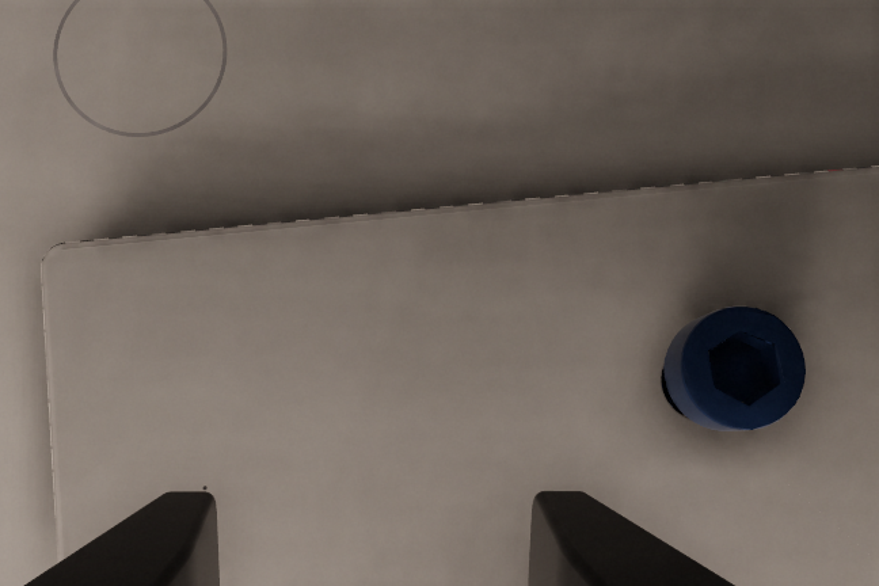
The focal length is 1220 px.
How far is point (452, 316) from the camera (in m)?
0.140
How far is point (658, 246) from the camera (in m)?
0.141
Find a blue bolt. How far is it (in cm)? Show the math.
Pixel: (708, 387)
Endpoints: (733, 306), (733, 431)
Size in pixels = 431 − 306 = 125 px
Real size ≈ 1.3 cm
Depth = focal length × real size ÷ size in pixels = 1220 × 1.3 ÷ 125 = 12.7 cm
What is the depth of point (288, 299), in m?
0.140
